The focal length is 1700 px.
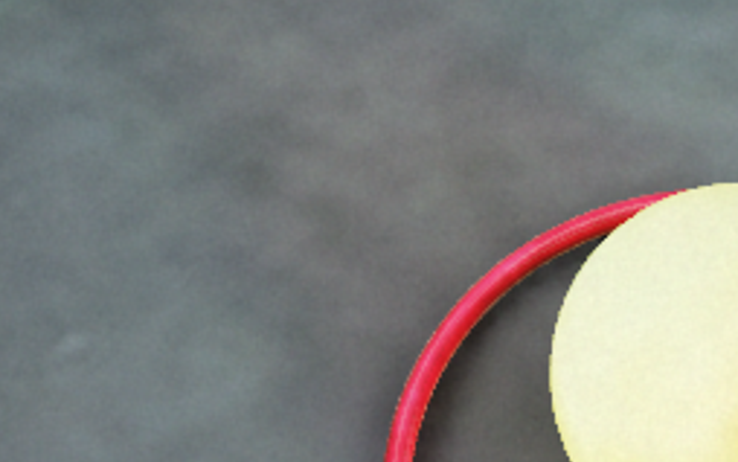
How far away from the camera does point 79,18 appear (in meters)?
0.404

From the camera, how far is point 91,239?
0.366 metres

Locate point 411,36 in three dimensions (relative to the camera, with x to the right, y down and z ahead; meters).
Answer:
(0.010, -0.045, 0.388)

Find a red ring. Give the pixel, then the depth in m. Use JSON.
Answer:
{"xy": [399, 440], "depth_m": 0.321}

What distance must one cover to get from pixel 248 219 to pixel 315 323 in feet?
0.103

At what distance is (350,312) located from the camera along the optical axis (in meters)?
0.346

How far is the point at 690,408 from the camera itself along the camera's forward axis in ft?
0.850

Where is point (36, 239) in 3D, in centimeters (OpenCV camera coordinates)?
(-7.1, 0.2, 36.7)

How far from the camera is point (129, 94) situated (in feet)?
1.275

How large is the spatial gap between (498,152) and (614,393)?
4.25 inches

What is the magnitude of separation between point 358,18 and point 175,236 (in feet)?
0.231

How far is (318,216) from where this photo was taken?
36.2 centimetres

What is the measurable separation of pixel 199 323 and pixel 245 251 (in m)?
0.020

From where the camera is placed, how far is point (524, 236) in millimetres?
352

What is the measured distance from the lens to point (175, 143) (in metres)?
0.378
